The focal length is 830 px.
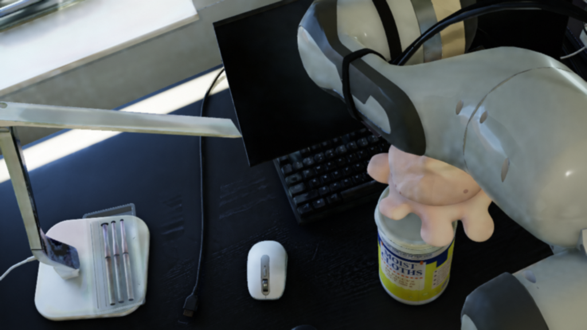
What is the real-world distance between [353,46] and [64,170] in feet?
2.71

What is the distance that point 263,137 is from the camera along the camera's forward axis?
1254mm

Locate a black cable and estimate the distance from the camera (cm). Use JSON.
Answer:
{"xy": [188, 311], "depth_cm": 127.6}

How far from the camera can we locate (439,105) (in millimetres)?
649

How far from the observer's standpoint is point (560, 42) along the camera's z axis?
1.32 m

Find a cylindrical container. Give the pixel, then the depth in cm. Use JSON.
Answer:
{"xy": [400, 284], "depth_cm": 119.7}

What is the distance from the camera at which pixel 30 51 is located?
1537mm

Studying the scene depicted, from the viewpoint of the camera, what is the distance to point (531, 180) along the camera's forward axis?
1.789 feet

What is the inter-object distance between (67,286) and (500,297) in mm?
925

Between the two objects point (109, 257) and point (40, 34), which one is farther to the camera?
point (40, 34)

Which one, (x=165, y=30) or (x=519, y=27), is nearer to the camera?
(x=519, y=27)

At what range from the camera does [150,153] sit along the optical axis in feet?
4.75

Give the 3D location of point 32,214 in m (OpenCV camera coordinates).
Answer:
(-0.364, 0.069, 1.159)

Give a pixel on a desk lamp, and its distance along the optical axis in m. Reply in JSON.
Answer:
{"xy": [53, 290], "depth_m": 1.317}

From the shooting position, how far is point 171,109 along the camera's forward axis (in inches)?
58.81

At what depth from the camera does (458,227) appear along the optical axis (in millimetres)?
1313

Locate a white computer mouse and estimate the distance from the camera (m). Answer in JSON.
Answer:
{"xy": [269, 254], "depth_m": 1.287}

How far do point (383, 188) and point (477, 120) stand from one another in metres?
0.73

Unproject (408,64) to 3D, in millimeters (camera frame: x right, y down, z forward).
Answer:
(115, -100, 829)

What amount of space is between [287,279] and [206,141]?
304 mm

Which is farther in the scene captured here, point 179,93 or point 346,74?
point 179,93

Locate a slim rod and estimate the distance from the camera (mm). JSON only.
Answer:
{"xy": [126, 252], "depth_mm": 1327}
